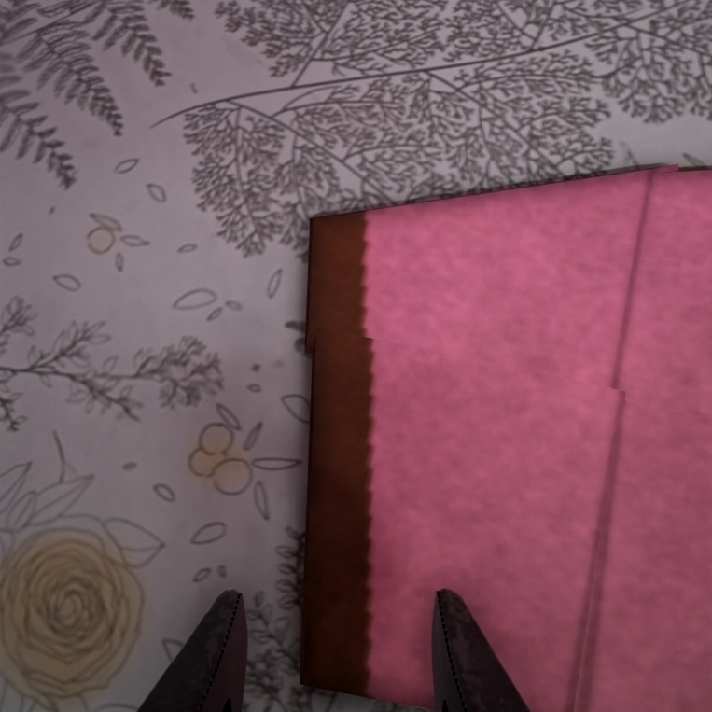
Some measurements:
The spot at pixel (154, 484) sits 5 in from the camera.
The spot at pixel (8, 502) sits 5 in from the camera.
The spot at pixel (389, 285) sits 5 in from the camera.
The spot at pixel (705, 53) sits 5 in from the camera.
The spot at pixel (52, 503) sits 5 in from the camera.
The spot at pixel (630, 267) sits 5 in from the camera.
